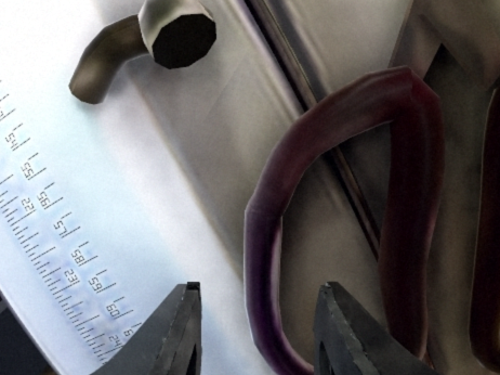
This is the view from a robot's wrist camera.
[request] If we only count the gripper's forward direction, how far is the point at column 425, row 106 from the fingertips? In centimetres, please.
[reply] 2.9cm
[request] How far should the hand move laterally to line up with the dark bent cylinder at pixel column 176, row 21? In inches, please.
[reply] left: 0.7in
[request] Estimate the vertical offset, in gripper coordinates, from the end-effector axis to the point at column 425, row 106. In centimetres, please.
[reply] up: 3.9cm
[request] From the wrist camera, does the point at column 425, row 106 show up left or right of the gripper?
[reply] right
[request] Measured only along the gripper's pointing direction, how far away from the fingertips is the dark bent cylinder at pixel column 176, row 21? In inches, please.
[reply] 0.7in
